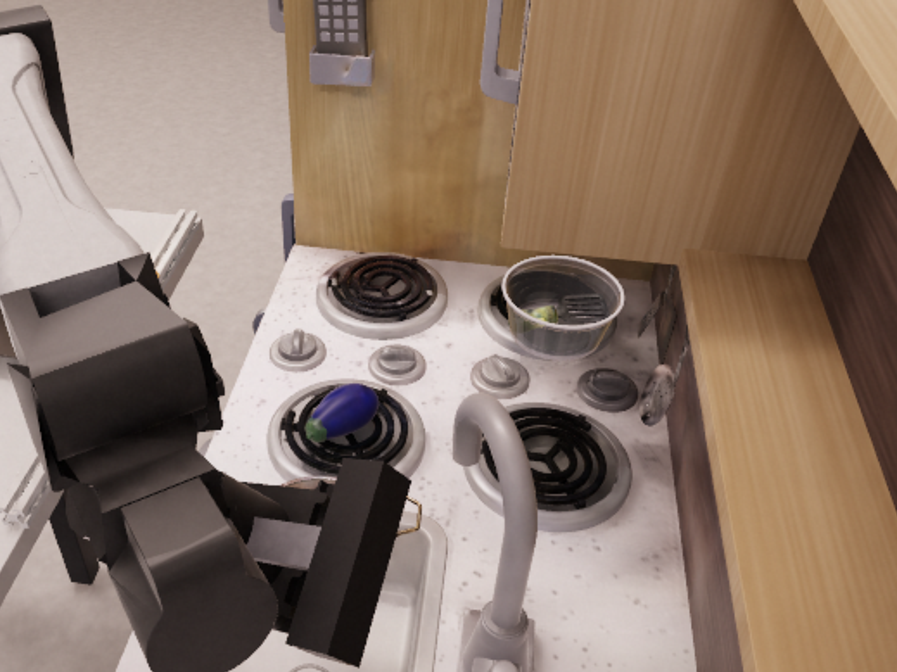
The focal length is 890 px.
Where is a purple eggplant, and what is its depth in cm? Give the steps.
Pixel: (363, 405)
Edges: (330, 392), (350, 433)
Span in the image = √((350 − 330)² + (433 − 392)²) = 46 px
Actual span ≈ 3.8 cm
Distance from the camera = focal length × actual span ÷ span in the image = 890 × 3.8 ÷ 46 = 73.5 cm
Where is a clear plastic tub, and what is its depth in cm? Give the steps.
Pixel: (545, 289)
Edges: (508, 308), (622, 308)
Span in the image = 622 − 508 = 114 px
Actual span ≈ 10.2 cm
Distance from the camera = focal length × actual span ÷ span in the image = 890 × 10.2 ÷ 114 = 79.6 cm
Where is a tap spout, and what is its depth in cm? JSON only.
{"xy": [521, 489], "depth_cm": 47.6}
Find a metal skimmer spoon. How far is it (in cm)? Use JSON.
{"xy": [650, 394], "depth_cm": 74.7}
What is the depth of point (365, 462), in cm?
42.5
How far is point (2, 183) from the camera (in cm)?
41.4
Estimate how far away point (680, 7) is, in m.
0.41
